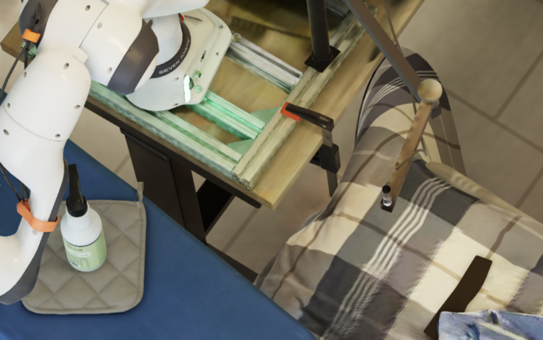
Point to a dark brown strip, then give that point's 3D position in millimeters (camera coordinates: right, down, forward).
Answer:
[473,275], at (355, 185, 3606)

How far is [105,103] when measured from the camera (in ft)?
12.184

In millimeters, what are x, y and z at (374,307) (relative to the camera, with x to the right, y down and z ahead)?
(180, 241, 3594)

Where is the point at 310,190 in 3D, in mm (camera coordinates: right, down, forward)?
(85, 45, 4485)

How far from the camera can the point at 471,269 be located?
3612 millimetres

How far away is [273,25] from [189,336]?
0.654 m

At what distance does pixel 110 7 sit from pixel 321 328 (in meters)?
0.815

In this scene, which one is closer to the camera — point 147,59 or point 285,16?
point 147,59

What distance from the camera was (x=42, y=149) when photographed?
2.999 m

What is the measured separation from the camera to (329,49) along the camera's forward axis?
143.51 inches

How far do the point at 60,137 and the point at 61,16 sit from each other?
0.585 ft

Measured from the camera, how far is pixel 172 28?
11.364 ft

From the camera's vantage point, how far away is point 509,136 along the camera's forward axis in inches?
177.71

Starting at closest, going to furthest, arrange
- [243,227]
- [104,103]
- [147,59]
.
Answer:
[147,59] < [104,103] < [243,227]

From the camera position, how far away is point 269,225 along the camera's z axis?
175.41 inches

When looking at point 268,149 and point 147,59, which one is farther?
point 268,149

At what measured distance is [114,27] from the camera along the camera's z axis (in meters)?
3.024

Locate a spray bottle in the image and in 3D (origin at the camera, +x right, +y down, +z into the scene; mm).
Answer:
(82, 246), at (-310, 125, 3366)

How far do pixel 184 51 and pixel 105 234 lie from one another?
1.135 ft
